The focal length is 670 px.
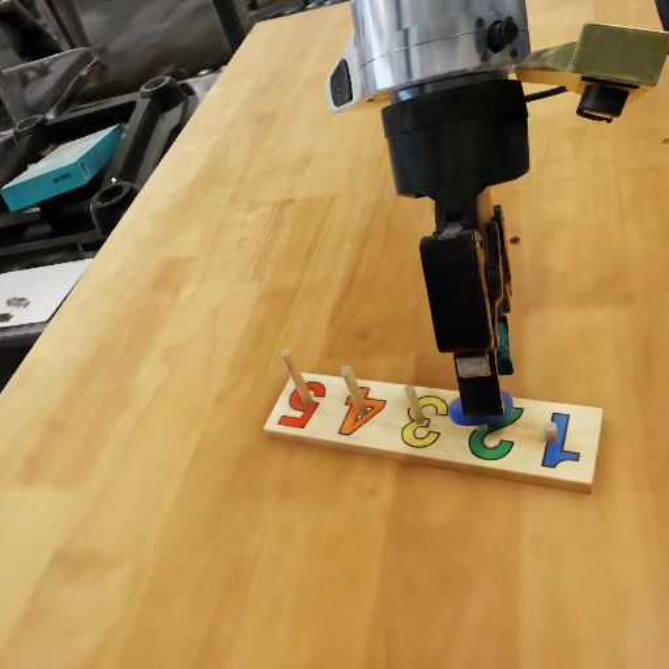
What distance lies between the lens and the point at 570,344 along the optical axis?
1.486ft

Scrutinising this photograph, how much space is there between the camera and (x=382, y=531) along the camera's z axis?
393 millimetres

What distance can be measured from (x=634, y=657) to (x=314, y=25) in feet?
3.272

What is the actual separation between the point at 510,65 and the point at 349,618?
0.977ft

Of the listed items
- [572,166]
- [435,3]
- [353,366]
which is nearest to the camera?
[435,3]

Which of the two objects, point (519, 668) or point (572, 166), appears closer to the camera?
point (519, 668)

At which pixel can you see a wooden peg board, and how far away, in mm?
(563, 431), 392 mm

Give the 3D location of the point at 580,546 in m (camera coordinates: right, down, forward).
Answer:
(0.131, 0.113, 0.354)

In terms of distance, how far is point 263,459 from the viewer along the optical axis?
457mm

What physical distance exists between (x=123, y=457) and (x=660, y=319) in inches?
15.44

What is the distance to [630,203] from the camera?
53.8 centimetres

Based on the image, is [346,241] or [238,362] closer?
[238,362]

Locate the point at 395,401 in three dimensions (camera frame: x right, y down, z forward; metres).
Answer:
(0.041, 0.045, 0.445)

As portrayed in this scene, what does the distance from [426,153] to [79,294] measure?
463 millimetres

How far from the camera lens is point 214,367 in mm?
539

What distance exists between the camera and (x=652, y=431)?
389 millimetres

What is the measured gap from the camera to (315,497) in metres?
0.423

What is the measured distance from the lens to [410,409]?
16.51 inches
